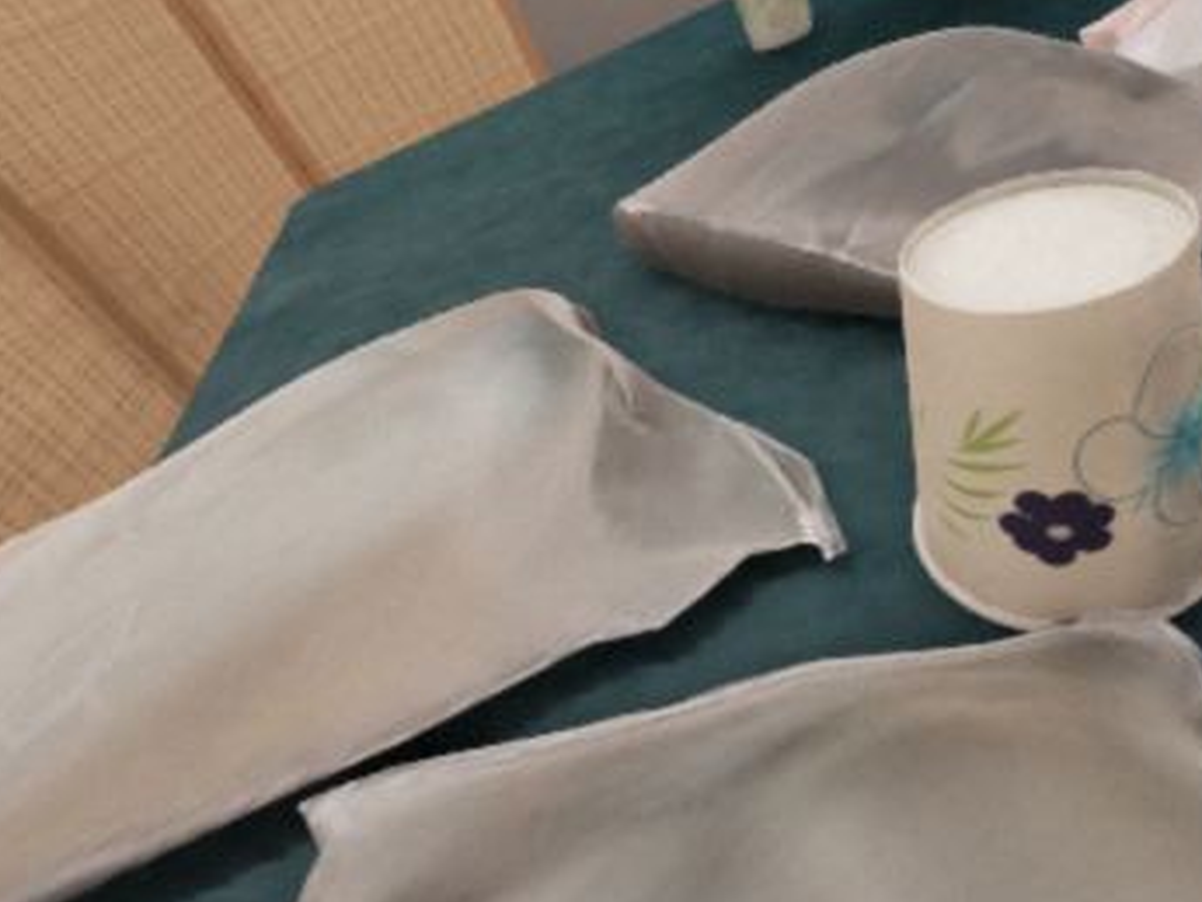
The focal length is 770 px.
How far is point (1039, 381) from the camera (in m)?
0.138
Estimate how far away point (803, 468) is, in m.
0.235
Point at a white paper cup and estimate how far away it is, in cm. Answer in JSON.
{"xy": [1012, 447], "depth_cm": 14.9}
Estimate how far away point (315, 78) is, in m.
1.336
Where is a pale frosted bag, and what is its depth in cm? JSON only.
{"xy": [454, 496], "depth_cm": 22.8}
